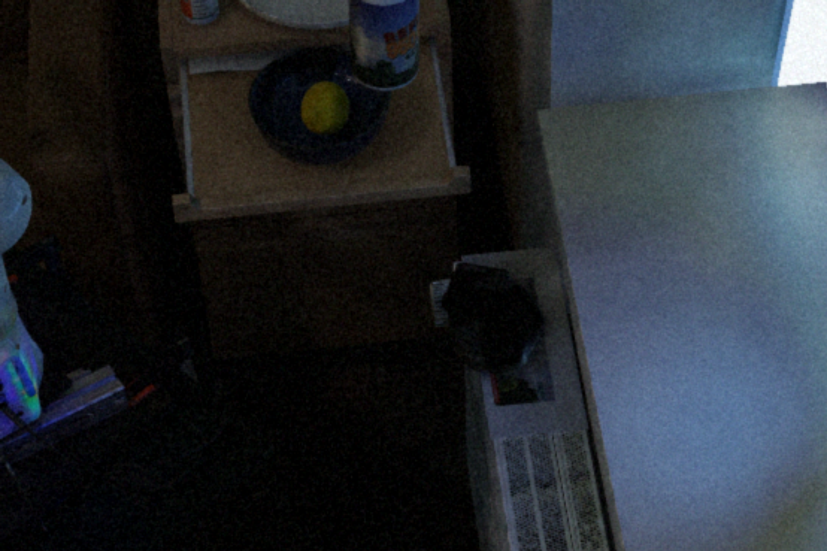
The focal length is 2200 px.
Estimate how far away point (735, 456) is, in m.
2.484
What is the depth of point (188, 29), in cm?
299.7
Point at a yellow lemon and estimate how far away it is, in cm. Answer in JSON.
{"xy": [329, 108], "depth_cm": 285.8}
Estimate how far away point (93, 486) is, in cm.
251.4
